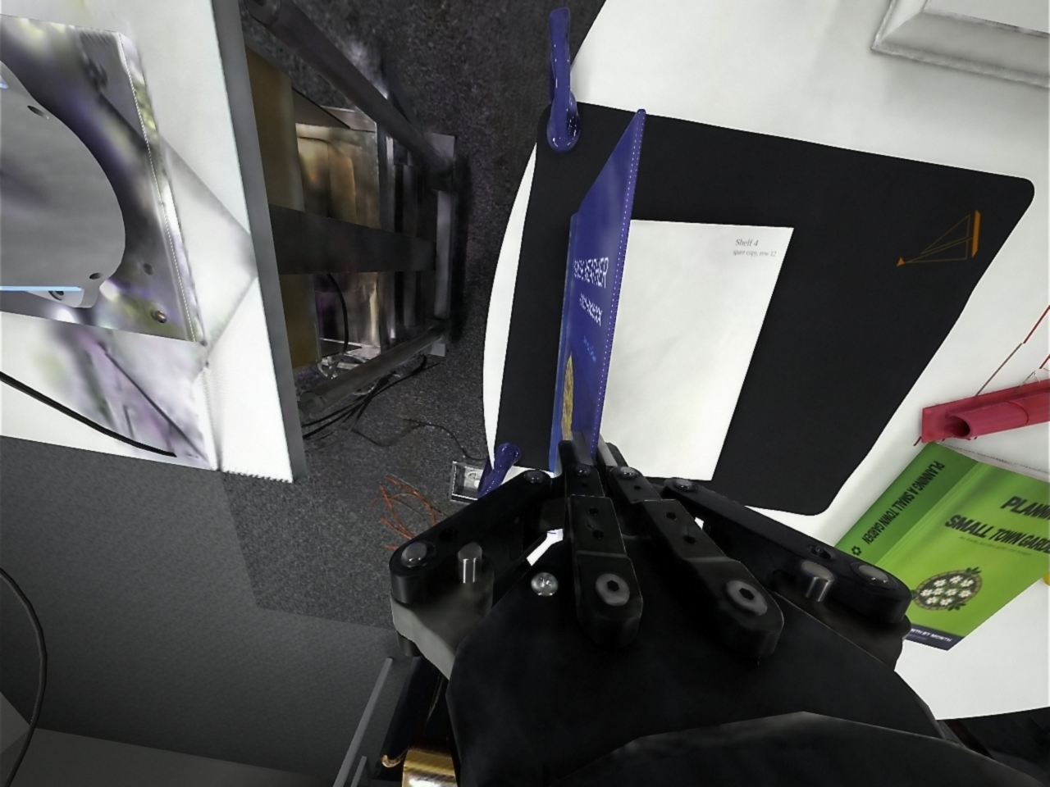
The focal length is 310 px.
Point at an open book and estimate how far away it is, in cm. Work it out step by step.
Location: (626, 353)
Edges: (565, 282), (755, 344)
Span in the image = sqrt((755 - 565)^2 + (344 - 282)^2) = 200 px
True span: about 19.0 cm
Distance = focal length * true span / span in the image = 310 * 19.0 / 200 = 29.4 cm
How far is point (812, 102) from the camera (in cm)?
25.6
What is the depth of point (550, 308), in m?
0.33
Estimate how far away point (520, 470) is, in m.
0.41
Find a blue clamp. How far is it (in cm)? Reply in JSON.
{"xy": [563, 107], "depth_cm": 24.9}
